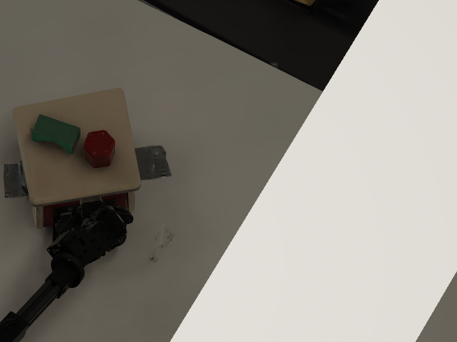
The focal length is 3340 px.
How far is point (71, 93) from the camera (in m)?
4.659
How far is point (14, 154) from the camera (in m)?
4.627
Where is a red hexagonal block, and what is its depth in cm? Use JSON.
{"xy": [96, 157], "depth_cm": 447.1}
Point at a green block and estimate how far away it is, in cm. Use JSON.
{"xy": [45, 129], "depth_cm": 449.4}
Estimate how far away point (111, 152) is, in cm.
447.7
